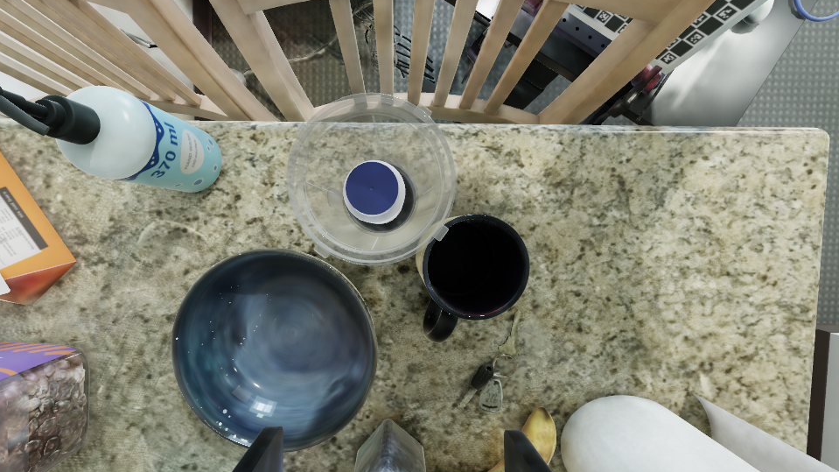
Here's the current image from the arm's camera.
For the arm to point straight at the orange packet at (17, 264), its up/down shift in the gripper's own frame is seventy millimetres up.
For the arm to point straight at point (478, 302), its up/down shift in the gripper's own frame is thirty-six millimetres up.
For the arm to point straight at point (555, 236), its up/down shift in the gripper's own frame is one hundred one millimetres up.
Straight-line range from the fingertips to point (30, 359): three hundred ninety-eight millimetres.
